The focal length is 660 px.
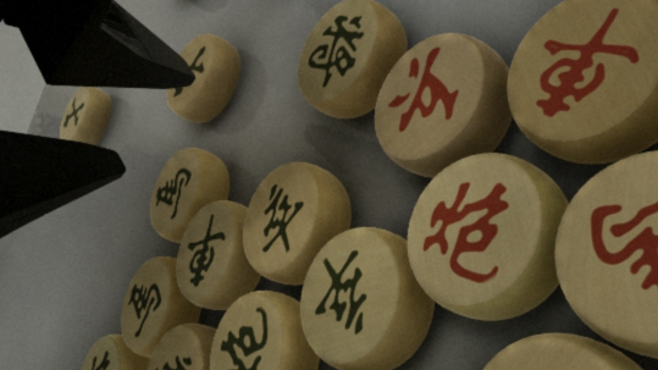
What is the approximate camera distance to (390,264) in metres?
0.157

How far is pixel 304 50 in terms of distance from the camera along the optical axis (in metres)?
0.212

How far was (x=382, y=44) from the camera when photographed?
0.188 metres

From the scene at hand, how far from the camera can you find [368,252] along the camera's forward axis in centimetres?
16.3

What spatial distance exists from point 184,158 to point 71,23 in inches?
3.75

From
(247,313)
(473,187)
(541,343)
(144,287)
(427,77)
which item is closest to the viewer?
(541,343)

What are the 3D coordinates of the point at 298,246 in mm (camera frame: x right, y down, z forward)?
(-8, 17, 183)

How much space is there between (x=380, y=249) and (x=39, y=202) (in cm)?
11.8

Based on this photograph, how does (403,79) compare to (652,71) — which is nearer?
(652,71)

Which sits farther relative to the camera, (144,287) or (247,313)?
(144,287)

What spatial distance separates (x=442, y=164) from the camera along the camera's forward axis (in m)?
0.160

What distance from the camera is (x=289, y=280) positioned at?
189 mm

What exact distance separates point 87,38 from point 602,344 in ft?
0.426

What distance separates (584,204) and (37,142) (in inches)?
7.18

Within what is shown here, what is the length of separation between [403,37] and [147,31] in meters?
0.084

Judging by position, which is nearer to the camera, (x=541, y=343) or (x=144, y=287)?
(x=541, y=343)

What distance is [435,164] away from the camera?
161 mm

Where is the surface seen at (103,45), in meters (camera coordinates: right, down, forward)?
(-0.057, -0.035, 0.166)

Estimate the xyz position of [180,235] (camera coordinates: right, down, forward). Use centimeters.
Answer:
(-5.4, 1.8, 23.9)

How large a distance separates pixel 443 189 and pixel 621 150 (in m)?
0.037

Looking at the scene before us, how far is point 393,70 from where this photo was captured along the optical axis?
178mm

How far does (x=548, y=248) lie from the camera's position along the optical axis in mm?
132

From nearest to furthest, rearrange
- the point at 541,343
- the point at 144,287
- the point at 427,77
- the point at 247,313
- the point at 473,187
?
the point at 541,343 < the point at 473,187 < the point at 427,77 < the point at 247,313 < the point at 144,287
